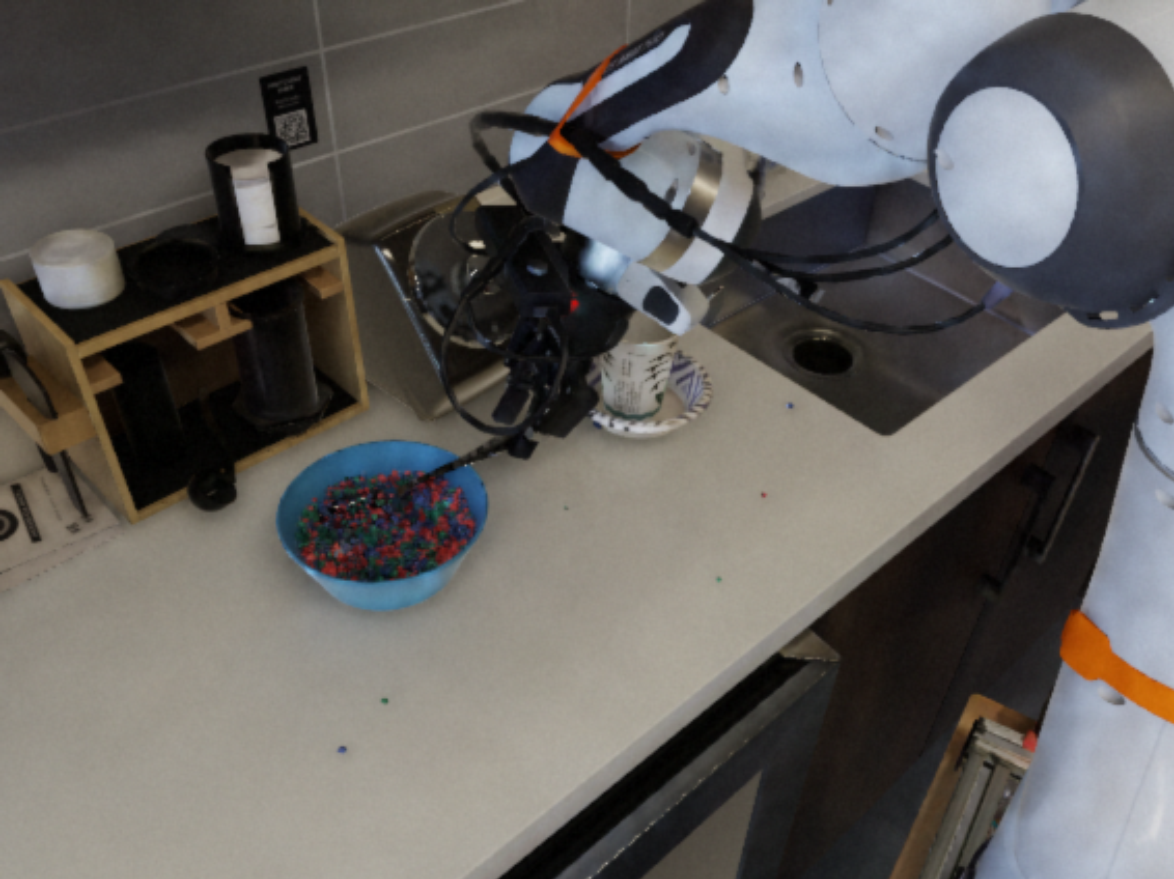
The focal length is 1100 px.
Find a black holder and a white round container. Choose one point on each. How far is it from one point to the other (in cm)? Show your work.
Black holder: pixel (243, 179), depth ≈ 92.3 cm
White round container: pixel (69, 278), depth ≈ 87.0 cm
Offset in the image plane ≈ 15.1 cm
Depth offset = 92.3 - 87.0 = 5.3 cm
Total distance = sqrt(offset in the image plane^2 + depth offset^2) = sqrt(15.1^2 + 5.3^2) = 16.0 cm
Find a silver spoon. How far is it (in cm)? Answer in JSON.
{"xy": [469, 459], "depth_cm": 97.9}
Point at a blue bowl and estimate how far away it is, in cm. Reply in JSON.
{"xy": [372, 459], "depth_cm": 99.7}
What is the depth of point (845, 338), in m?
1.583
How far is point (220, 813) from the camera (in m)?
0.789
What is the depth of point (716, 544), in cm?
102.3
